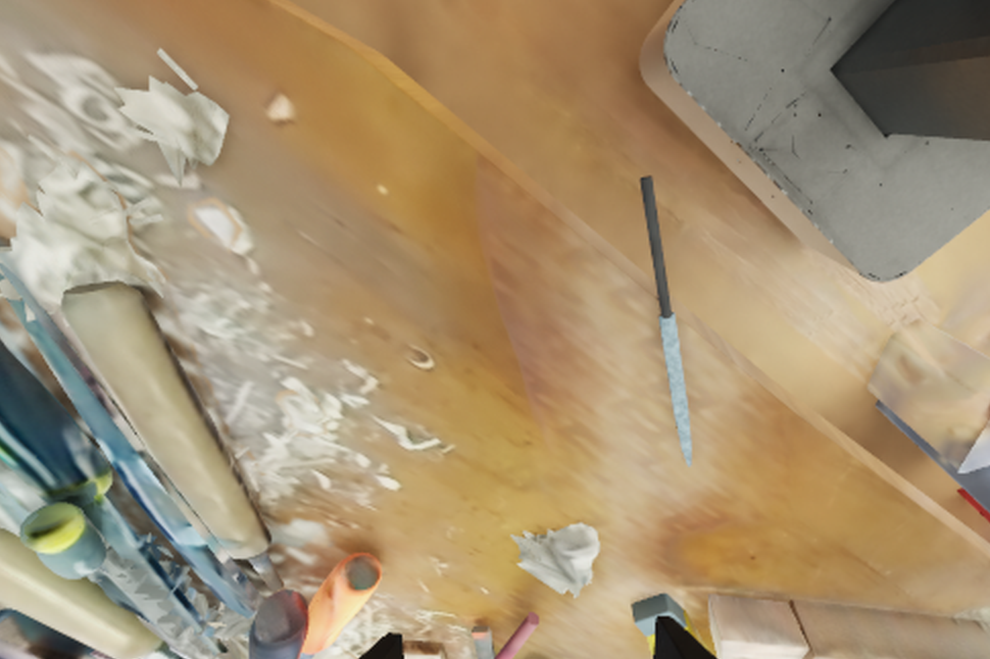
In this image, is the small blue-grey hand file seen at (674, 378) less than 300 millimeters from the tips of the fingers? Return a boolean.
true

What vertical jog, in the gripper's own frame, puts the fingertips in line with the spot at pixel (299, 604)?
down by 101 millimeters

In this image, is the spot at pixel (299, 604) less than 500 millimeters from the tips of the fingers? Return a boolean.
true

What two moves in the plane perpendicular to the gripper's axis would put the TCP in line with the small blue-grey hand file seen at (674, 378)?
right by 61 millimeters and up by 25 millimeters

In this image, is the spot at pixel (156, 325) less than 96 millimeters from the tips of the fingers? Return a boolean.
false

